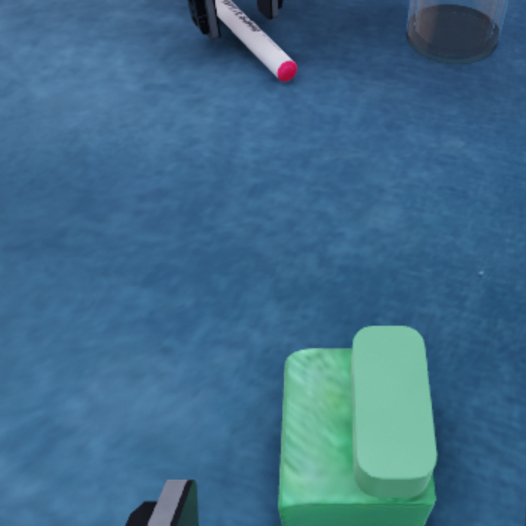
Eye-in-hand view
**Find: distance between gripper tips and the green block at pixel (384, 459). Don't use digits.**
Fifty-four millimetres.

**Give me the side offset to the surface at (401, 486), measured from the fingertips. Don't use digits.**
Right: seventeen millimetres.

**Where along the depth axis is the surface at (401, 486), counting from the camera? Don't use digits.**
Two hundred twenty-one millimetres.

**Give the along-axis distance from the fingertip plane to the surface at (354, 384). Don't use digits.**
Seventy-one millimetres.

